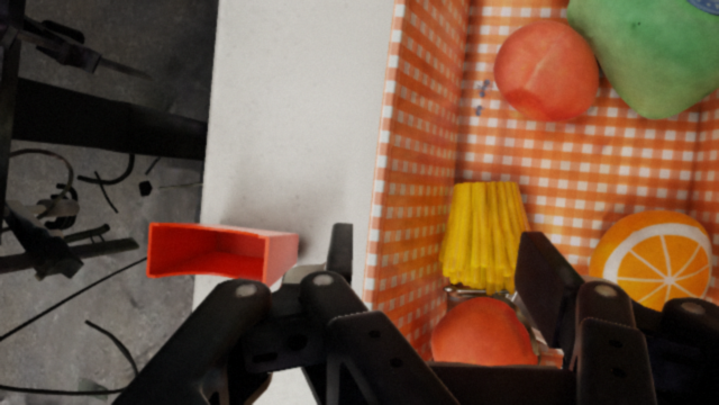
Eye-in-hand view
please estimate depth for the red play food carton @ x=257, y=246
32.8 centimeters.
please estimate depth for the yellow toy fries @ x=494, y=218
26.3 centimeters.
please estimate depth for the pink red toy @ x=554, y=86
23.4 centimeters.
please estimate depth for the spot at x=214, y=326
10.1 centimeters.
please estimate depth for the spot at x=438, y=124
25.4 centimeters.
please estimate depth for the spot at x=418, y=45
22.0 centimeters.
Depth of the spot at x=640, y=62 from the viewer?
22.2 centimeters.
